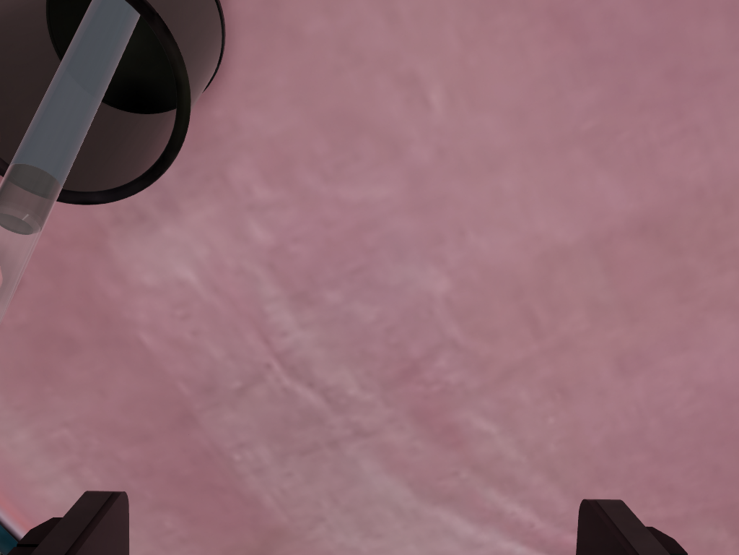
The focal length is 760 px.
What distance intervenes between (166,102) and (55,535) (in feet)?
0.947

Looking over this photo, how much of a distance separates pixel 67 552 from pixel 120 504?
2.2cm

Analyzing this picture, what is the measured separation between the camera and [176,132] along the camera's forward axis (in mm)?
280

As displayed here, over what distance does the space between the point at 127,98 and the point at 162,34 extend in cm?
12.1

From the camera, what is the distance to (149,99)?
0.374 m

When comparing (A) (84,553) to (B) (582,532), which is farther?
(B) (582,532)

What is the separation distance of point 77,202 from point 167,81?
0.331ft

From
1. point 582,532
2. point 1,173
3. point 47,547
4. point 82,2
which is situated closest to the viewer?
point 47,547

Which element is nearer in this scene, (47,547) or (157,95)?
(47,547)

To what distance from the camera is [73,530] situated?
0.122m

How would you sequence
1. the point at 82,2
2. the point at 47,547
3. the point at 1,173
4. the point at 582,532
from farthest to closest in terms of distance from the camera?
the point at 82,2 > the point at 1,173 > the point at 582,532 > the point at 47,547

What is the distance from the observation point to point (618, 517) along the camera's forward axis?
0.133 metres

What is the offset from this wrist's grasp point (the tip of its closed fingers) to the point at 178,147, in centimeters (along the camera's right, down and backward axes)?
(-6.8, -9.8, -13.3)

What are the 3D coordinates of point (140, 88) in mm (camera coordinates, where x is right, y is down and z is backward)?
(-112, -92, -371)

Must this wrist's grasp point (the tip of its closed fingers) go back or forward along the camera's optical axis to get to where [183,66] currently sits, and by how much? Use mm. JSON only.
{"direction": "forward", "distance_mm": 119}

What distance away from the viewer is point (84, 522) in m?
0.125

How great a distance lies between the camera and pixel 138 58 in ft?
1.192

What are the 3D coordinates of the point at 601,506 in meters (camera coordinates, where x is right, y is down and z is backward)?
(0.042, 0.042, -0.137)

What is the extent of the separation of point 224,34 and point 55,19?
0.079m

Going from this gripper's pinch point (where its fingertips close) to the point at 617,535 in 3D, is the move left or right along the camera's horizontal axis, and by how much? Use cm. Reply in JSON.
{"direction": "right", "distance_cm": 4.4}

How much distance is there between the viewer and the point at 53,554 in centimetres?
11.4

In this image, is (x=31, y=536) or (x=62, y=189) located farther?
(x=62, y=189)

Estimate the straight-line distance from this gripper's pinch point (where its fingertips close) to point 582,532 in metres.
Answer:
0.044

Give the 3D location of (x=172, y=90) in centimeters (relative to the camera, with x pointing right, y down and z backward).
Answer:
(-9.6, -9.1, -37.1)

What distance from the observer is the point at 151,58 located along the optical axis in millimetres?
363

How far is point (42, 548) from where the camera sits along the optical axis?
116 millimetres
